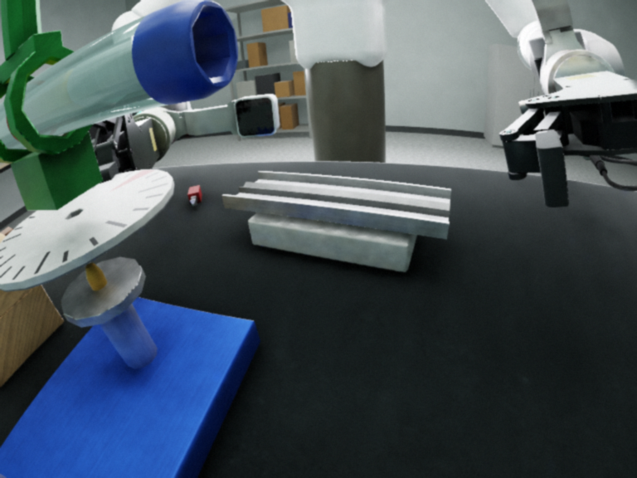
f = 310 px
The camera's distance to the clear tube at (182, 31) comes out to 1.8 inches.
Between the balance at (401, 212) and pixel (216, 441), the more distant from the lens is the balance at (401, 212).
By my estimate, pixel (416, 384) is 5.7 inches from the camera.
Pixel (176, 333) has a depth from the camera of 6.2 inches.
